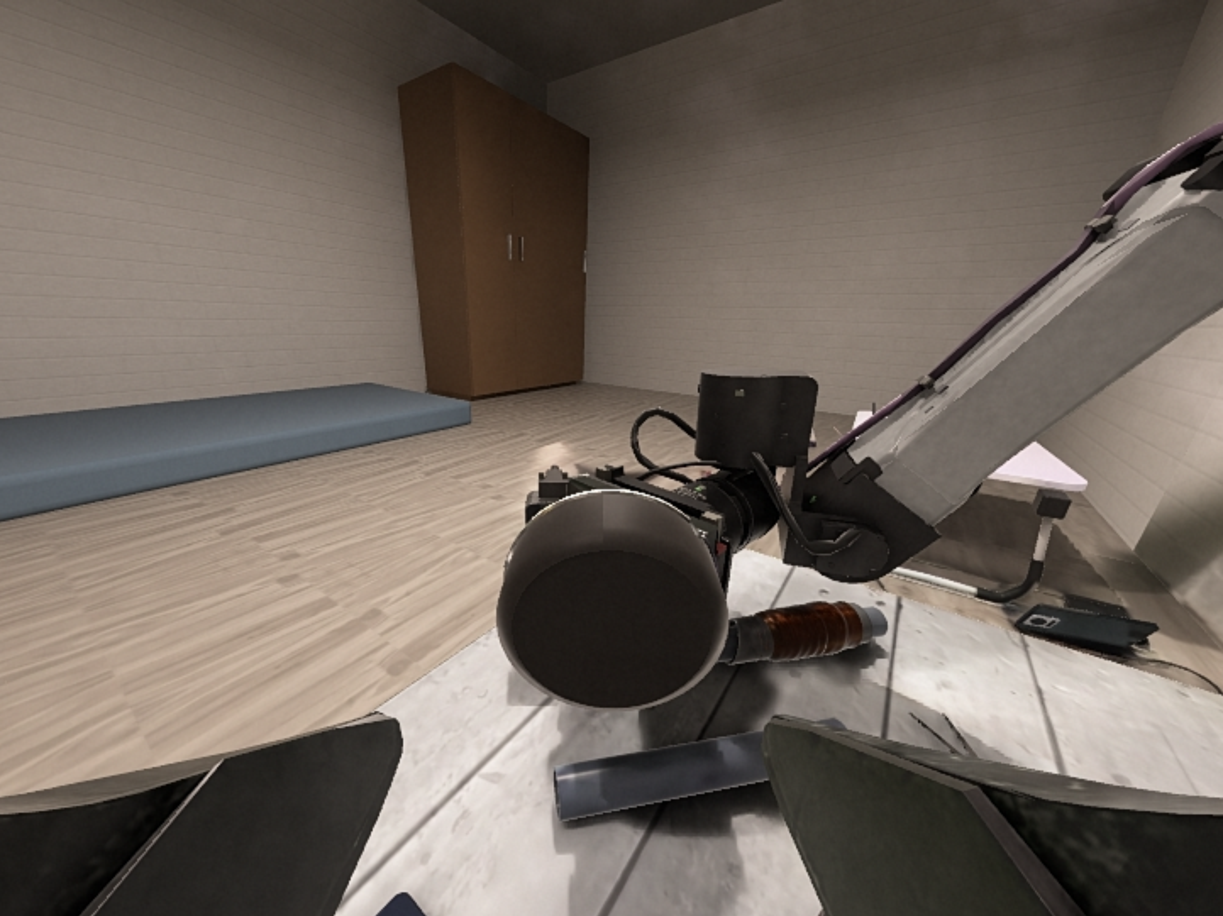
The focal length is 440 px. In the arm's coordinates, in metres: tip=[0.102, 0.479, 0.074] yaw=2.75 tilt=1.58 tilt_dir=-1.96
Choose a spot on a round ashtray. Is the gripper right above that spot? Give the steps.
Round ashtray: at (566, 603)
Going straight down, the gripper lands: below the image
Gap right in the image ≈ -0.004 m
Gap up in the image ≈ 0.047 m
Image right, in the arm's axes = (cos(yaw), sin(yaw)) = (cos(2.75), sin(2.75)) = (-0.924, 0.382)
Image up, in the arm's axes = (-sin(yaw), cos(yaw)) = (-0.382, -0.924)
Move = gap right · image right + gap up · image up = -0.004 · (-0.924, 0.382) + 0.047 · (-0.382, -0.924) = (-0.014, -0.045) m
Goal = tip + move = (0.102, 0.479) + (-0.014, -0.045) = (0.088, 0.434) m
Length of the move = √((-0.014)² + (-0.045)²) = 0.047 m
Lined up (within 0.02 m)? 0.047 ≥ 0.02, so no
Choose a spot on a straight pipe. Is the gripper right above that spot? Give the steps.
Straight pipe: at (829, 625)
Going straight down, the gripper lands: below the image
Gap right in the image ≈ 0.189 m
Gap up in the image ≈ 0.194 m
Image right, in the arm's axes = (cos(yaw), sin(yaw)) = (cos(2.75), sin(2.75)) = (-0.924, 0.382)
Image up, in the arm's axes = (-sin(yaw), cos(yaw)) = (-0.382, -0.924)
Move = gap right · image right + gap up · image up = 0.189 · (-0.924, 0.382) + 0.194 · (-0.382, -0.924) = (-0.249, -0.107) m
Goal = tip + move = (0.102, 0.479) + (-0.249, -0.107) = (-0.147, 0.372) m
Length of the move = √((-0.249)² + (-0.107)²) = 0.271 m
Lined up (within 0.02 m)? 0.271 ≥ 0.02, so no
